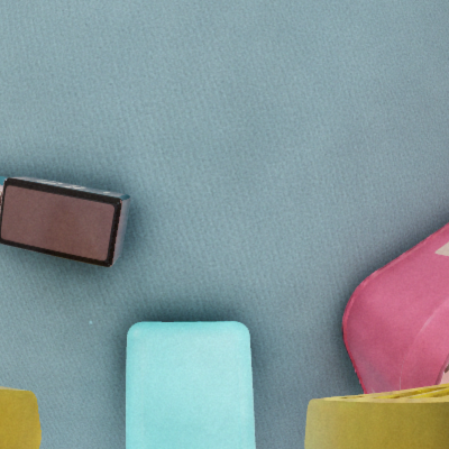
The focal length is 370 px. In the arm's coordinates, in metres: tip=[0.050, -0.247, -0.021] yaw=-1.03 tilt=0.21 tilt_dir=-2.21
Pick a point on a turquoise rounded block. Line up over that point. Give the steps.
Turquoise rounded block: pixel (186, 417)
Going straight down, the gripper lands at: (167, 355)
Gap right in the picture: about 0.005 m
Gap up in the picture: about -0.016 m
Picture right, in the arm's axes = (cos(yaw), sin(yaw)) = (cos(-1.03), sin(-1.03)) = (0.515, -0.857)
Picture up, in the arm's axes = (-sin(yaw), cos(yaw)) = (0.857, 0.515)
Move = gap right * picture right + gap up * picture up = 0.005 * (0.515, -0.857) + (-0.016) * (0.857, 0.515) = (-0.011, -0.013) m
Target = tip + move = (0.050, -0.247) + (-0.011, -0.013) = (0.039, -0.260) m
Distance to move = sqrt((-0.011)^2 + (-0.013)^2) = 0.017 m
Lined up to begin with (within 0.02 m)? 0.017 < 0.02, so yes
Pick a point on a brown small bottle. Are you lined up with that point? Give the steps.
Brown small bottle: pixel (37, 205)
Going straight down, the gripper lands at: (167, 355)
Gap right in the picture: about -0.035 m
Gap up in the picture: about 0.046 m
Picture right, in the arm's axes = (cos(yaw), sin(yaw)) = (cos(-1.03), sin(-1.03)) = (0.515, -0.857)
Picture up, in the arm's axes = (-sin(yaw), cos(yaw)) = (0.857, 0.515)
Move = gap right * picture right + gap up * picture up = -0.035 * (0.515, -0.857) + 0.046 * (0.857, 0.515) = (0.021, 0.054) m
Target = tip + move = (0.050, -0.247) + (0.021, 0.054) = (0.071, -0.193) m
Distance to move = sqrt(0.021^2 + 0.054^2) = 0.058 m
Lined up (within 0.02 m)? 0.058 >= 0.02, so no
